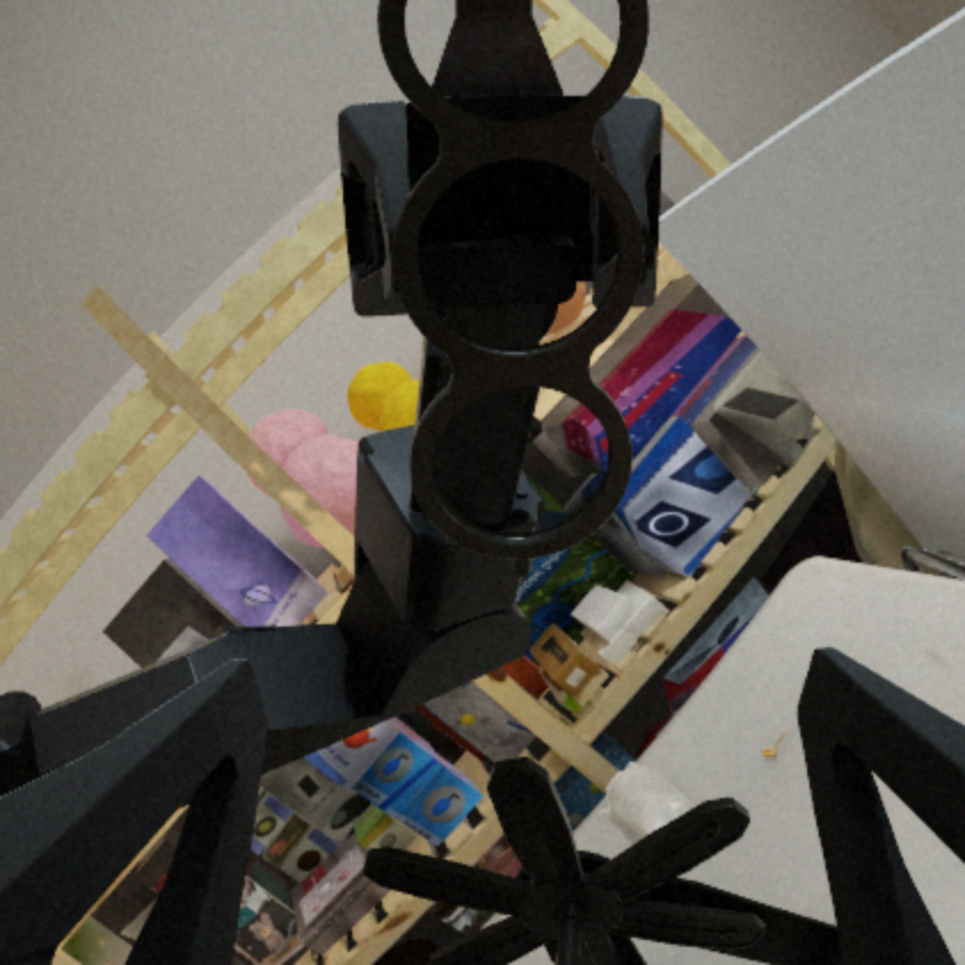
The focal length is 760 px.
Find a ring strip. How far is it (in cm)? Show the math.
Position in the image: (504, 367)
Endpoints: (393, 261), (642, 261)
Size in pixels = 642 - 393 = 249 px
Real size ≈ 5.4 cm
Distance = focal length × real size / size in pixels = 760 × 5.4 / 249 = 16.5 cm
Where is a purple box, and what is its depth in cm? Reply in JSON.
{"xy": [220, 563], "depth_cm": 108.4}
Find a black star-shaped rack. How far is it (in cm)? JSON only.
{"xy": [595, 906], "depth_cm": 40.1}
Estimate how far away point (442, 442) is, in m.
0.373
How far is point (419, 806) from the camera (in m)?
1.175
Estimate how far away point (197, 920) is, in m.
0.084
